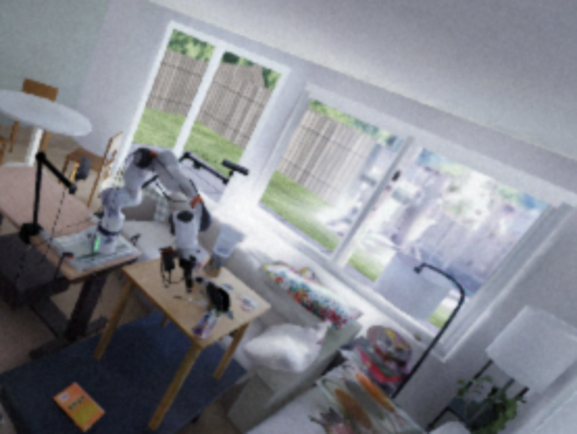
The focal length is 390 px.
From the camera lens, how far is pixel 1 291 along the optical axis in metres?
2.019

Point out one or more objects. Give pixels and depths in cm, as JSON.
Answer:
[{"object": "patterned cushion", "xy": [384, 424], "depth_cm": 236.1}, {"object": "arc lamp", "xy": [396, 284], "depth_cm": 273.9}]

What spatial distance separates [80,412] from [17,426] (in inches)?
10.00

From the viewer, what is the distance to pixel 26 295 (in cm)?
204.5

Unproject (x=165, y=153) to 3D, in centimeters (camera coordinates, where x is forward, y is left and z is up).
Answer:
(168.2, 59.4, 27.6)

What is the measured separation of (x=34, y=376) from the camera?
147.5 centimetres

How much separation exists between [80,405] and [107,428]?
5.80 inches

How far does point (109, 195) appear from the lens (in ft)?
5.907

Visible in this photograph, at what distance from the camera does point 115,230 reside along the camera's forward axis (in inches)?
76.61

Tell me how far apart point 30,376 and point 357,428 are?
5.665ft

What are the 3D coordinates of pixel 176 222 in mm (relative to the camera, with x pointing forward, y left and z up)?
(1482, 478, -31)

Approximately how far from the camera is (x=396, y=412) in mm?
2438

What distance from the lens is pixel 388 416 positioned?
7.867 feet

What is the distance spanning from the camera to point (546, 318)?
2622 millimetres
